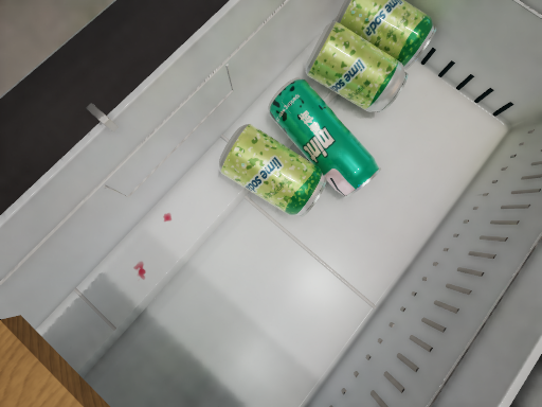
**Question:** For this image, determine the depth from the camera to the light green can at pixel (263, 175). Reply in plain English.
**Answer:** Close to 0.294 meters.

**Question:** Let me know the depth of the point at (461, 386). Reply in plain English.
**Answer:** It's about 0.203 meters away.

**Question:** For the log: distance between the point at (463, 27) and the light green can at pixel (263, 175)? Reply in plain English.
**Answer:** I'd say 0.300 meters.

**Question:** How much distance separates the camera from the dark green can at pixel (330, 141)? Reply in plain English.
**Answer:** Approximately 0.312 meters.

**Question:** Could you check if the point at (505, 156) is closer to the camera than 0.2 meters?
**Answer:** nope

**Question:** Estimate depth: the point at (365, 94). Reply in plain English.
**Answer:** The camera is 0.337 meters from the point at (365, 94).

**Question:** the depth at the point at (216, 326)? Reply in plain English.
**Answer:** About 0.330 meters.

